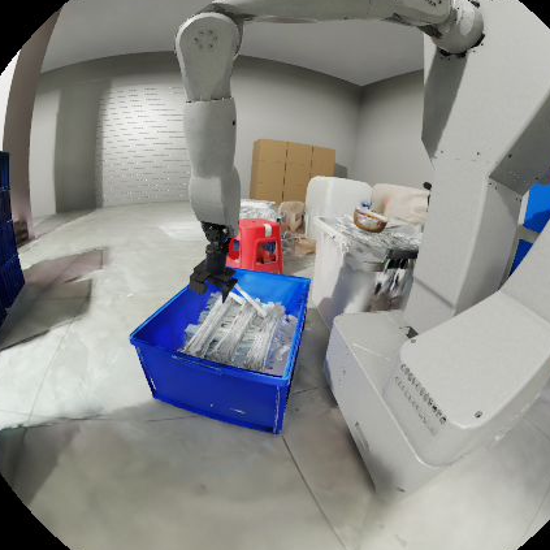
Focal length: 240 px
in the picture how much farther away the point at (457,323) is than the point at (195,63) 58 millimeters
Distance of the blue plastic crate at pixel (196,379) from the lens? 535 millimeters
Which one is farther, camera-wise: the point at (455,250) or the point at (216,215)? the point at (216,215)
What depth would a depth sensor at the camera report for the point at (216,379)? 517 millimeters
How far does the point at (455,250) sit from the blue plastic crate at pixel (196,379)? 642 millimeters
is the point at (509,267) closer than 400 millimeters to the camera
(yes/no) no
